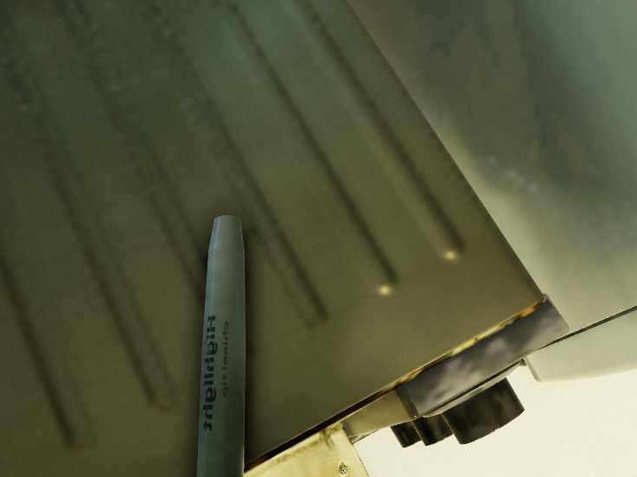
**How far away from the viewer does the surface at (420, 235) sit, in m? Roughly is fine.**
0.23m

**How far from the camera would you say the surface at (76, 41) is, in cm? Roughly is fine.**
25cm

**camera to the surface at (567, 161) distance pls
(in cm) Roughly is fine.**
31cm

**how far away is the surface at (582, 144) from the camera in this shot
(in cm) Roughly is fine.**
30cm

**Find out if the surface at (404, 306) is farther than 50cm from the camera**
No

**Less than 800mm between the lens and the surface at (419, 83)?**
Yes

